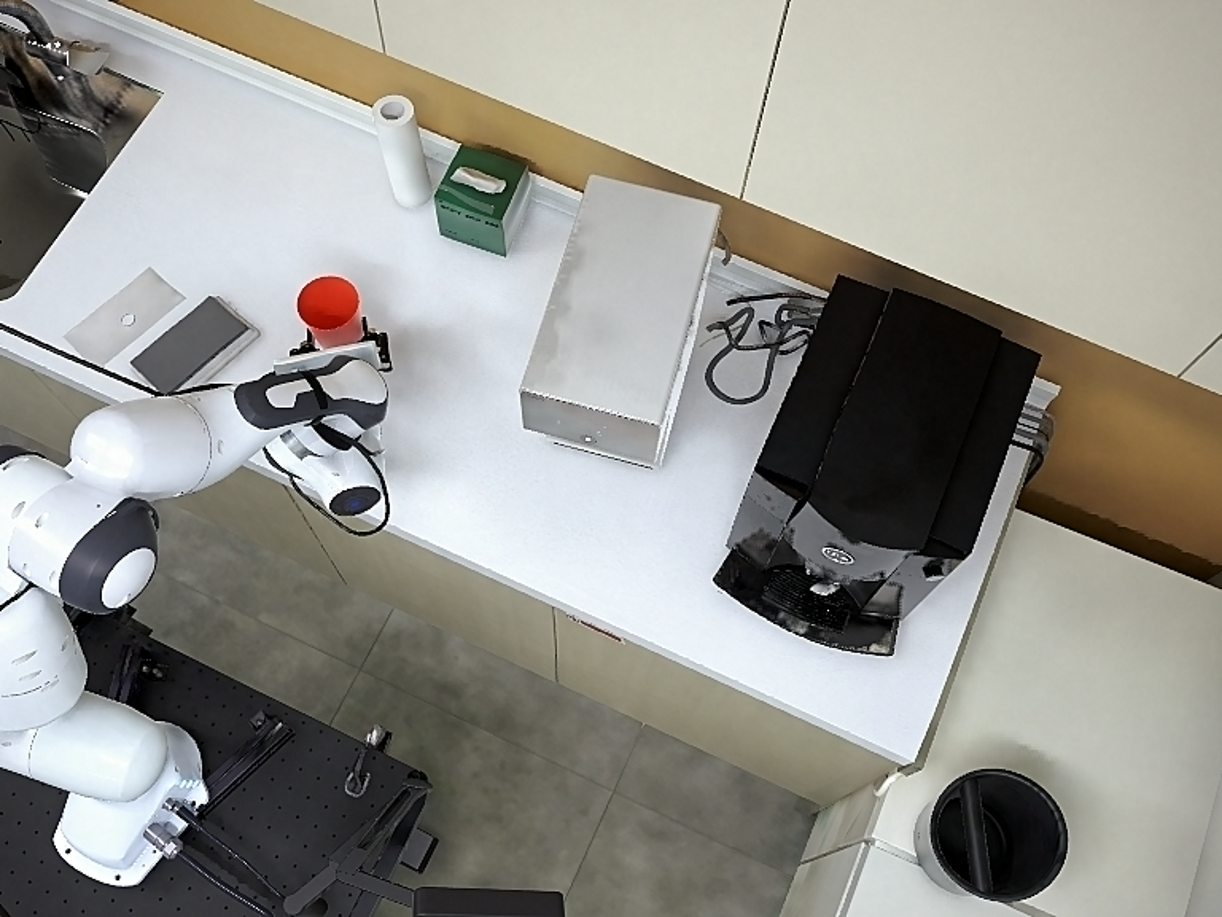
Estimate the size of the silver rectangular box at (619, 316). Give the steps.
Physical size ~ 34.9 cm
Edges: (583, 450), (654, 188)
Apparent size = sqrt((654 - 583)**2 + (450 - 188)**2) = 271 px
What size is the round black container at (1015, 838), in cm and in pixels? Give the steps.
Physical size ~ 17.4 cm
Edges: (953, 881), (1044, 789)
Apparent size = sqrt((1044 - 953)**2 + (881 - 789)**2) = 129 px
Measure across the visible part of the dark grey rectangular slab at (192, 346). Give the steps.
Physical size ~ 10.3 cm
Edges: (174, 324), (216, 374)
Apparent size = sqrt((216 - 174)**2 + (374 - 324)**2) = 65 px
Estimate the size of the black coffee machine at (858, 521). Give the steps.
Physical size ~ 50.1 cm
Edges: (810, 641), (945, 305)
Apparent size = sqrt((945 - 810)**2 + (641 - 305)**2) = 362 px
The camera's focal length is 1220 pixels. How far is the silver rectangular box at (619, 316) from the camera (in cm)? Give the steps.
Depth = focal length * physical size / apparent size = 1220 * 34.9 / 271 = 157.1 cm
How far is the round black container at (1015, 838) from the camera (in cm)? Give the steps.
Depth = focal length * physical size / apparent size = 1220 * 17.4 / 129 = 164.6 cm
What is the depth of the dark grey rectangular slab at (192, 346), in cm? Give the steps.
Depth = focal length * physical size / apparent size = 1220 * 10.3 / 65 = 193.3 cm
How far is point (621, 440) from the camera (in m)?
1.52
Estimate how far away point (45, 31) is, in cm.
199.4
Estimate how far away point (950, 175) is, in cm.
107.8
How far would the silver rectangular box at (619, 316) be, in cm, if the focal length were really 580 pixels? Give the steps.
Depth = focal length * physical size / apparent size = 580 * 34.9 / 271 = 74.7 cm
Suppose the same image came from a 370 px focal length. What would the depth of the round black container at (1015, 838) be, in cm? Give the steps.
Depth = focal length * physical size / apparent size = 370 * 17.4 / 129 = 49.9 cm
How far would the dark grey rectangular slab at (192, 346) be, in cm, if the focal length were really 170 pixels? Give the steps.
Depth = focal length * physical size / apparent size = 170 * 10.3 / 65 = 26.9 cm
